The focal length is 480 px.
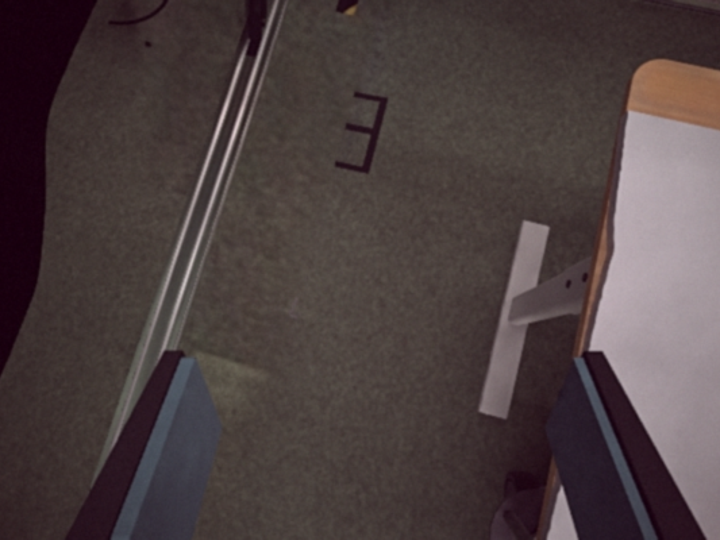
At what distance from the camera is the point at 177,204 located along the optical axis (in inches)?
45.53

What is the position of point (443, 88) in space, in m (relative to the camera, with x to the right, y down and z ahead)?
(0.202, -0.437, 1.153)

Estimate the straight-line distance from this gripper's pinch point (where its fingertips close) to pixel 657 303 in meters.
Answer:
0.401

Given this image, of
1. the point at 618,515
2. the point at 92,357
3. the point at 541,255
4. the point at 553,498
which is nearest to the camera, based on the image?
the point at 618,515

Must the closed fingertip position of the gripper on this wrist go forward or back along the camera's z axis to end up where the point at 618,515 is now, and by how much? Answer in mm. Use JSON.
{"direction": "back", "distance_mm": 30}

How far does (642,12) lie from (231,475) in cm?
143.7

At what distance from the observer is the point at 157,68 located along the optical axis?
122.3 cm

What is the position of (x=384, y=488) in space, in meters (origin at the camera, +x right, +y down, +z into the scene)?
(0.052, 0.458, 1.012)

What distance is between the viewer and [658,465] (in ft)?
0.276

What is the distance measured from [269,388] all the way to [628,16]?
1222mm

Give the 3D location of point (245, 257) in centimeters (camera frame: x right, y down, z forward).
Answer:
(-26.4, -3.0, 112.1)

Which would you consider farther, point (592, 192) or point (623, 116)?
point (592, 192)

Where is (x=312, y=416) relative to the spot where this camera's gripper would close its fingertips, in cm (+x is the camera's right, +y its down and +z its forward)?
(-10.7, 28.8, 93.3)

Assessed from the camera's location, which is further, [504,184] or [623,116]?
[504,184]

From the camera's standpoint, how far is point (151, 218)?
3.792 feet

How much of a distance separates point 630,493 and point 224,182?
1.139 metres

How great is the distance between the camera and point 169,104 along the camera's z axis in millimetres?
1203

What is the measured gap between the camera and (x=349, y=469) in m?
1.024

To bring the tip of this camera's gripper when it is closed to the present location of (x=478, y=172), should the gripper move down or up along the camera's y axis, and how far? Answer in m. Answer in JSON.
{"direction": "up", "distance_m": 0.258}

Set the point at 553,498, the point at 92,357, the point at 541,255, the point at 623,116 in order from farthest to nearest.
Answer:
the point at 92,357 > the point at 541,255 > the point at 623,116 > the point at 553,498

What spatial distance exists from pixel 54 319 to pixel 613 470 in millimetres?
1287

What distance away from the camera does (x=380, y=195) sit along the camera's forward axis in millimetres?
1121

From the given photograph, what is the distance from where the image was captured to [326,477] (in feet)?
3.363

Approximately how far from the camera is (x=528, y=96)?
1.133 meters

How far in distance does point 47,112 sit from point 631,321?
4.438 ft

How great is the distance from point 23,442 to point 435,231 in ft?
3.369

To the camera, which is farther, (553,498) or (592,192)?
(592,192)
